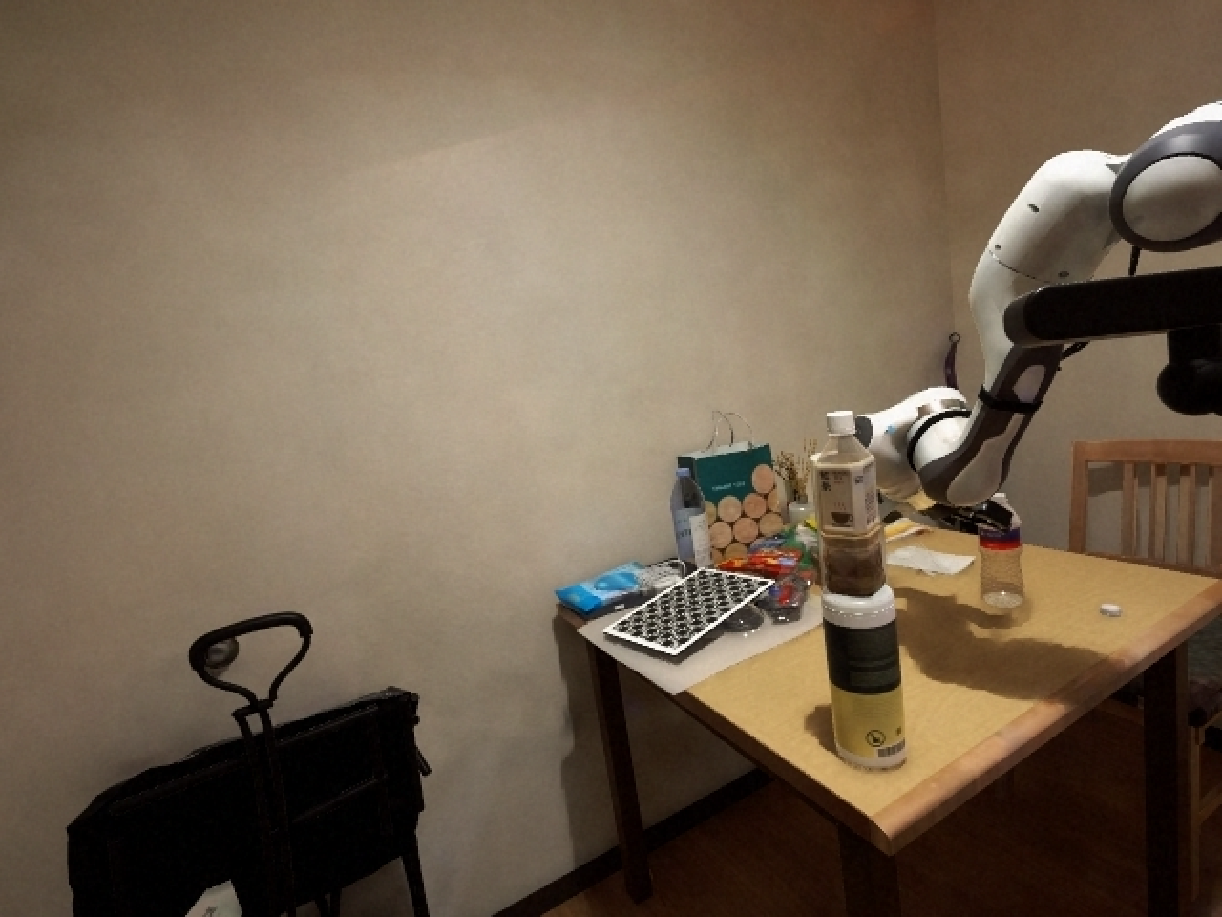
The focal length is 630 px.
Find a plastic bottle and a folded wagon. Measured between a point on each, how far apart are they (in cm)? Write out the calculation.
Plastic bottle: pixel (848, 539), depth ≈ 73.2 cm
Folded wagon: pixel (218, 831), depth ≈ 101.6 cm
Gap in the image plane ≈ 104.1 cm
Depth gap = 101.6 − 73.2 = 28.4 cm
Distance = √(gap in the image plane² + depth gap²) = √(104.1² + 28.4²) = 107.9 cm
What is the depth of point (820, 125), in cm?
177.8
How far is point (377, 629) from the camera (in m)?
1.307
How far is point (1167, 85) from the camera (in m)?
1.529
